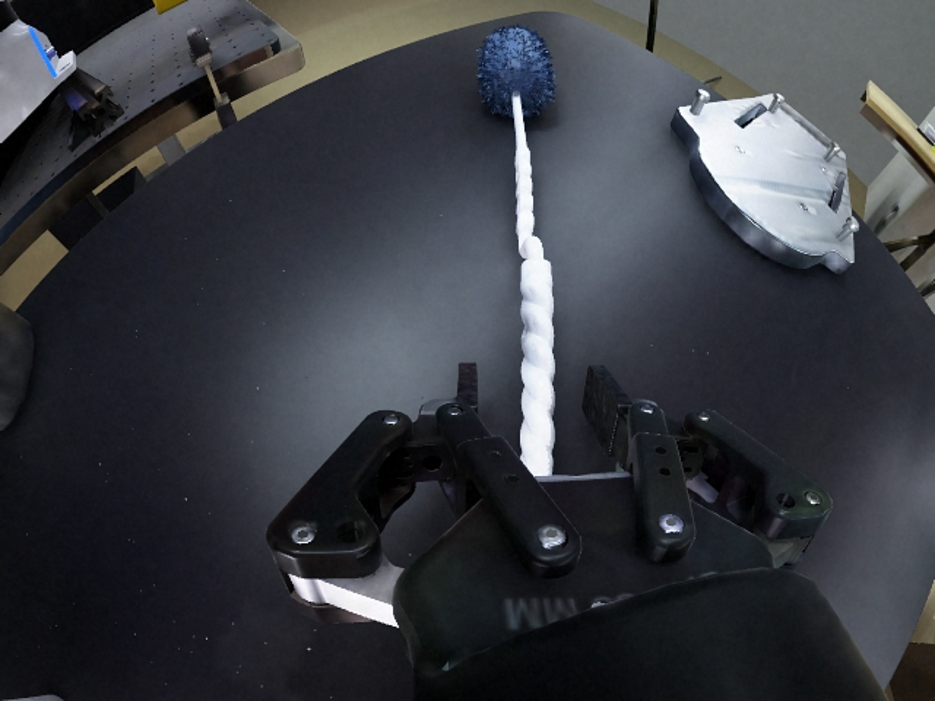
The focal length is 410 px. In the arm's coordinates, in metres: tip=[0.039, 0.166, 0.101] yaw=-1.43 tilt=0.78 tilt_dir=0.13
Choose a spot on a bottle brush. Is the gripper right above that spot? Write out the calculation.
Bottle brush: pixel (510, 78)
Going straight down, the gripper lands at: (528, 387)
Gap right in the image ≈ 0.002 m
Gap up in the image ≈ 0.214 m
Image right, in the arm's axes = (cos(yaw), sin(yaw)) = (cos(-1.43), sin(-1.43)) = (0.140, -0.990)
Image up, in the arm's axes = (-sin(yaw), cos(yaw)) = (0.990, 0.140)
Move = gap right × image right + gap up × image up = 0.002 × (0.140, -0.990) + 0.214 × (0.990, 0.140) = (0.212, 0.028) m
New position = tip + move = (0.039, 0.166) + (0.212, 0.028) = (0.251, 0.194) m
Length of the move = √(0.212² + 0.028²) = 0.214 m
Lined up (within 0.02 m)? 0.214 ≥ 0.02, so no
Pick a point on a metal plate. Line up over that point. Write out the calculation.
Metal plate: pixel (789, 173)
Going straight down, the gripper lands at: (528, 387)
Gap right in the image ≈ 0.244 m
Gap up in the image ≈ 0.181 m
Image right, in the arm's axes = (cos(yaw), sin(yaw)) = (cos(-1.43), sin(-1.43)) = (0.140, -0.990)
Image up, in the arm's axes = (-sin(yaw), cos(yaw)) = (0.990, 0.140)
Move = gap right × image right + gap up × image up = 0.244 × (0.140, -0.990) + 0.181 × (0.990, 0.140) = (0.213, -0.216) m
New position = tip + move = (0.039, 0.166) + (0.213, -0.216) = (0.252, -0.050) m
Length of the move = √(0.213² + (-0.216)²) = 0.303 m
Lined up already (within 0.02 m)? 0.303 ≥ 0.02, so no
